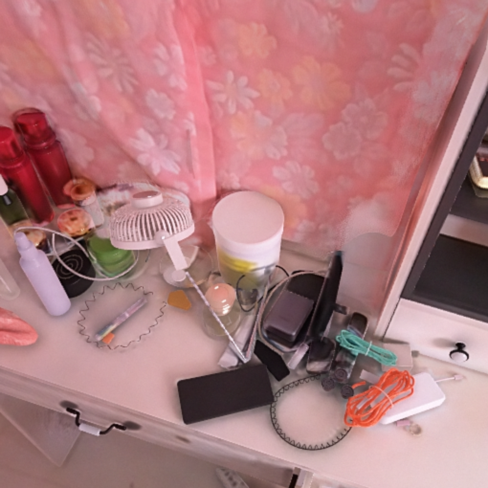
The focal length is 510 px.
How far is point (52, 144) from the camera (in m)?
0.88
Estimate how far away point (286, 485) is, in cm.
87.1
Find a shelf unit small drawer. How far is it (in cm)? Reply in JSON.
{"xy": [472, 337], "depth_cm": 78.9}
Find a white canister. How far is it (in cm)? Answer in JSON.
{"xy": [248, 213], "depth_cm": 82.9}
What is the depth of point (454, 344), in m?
0.82
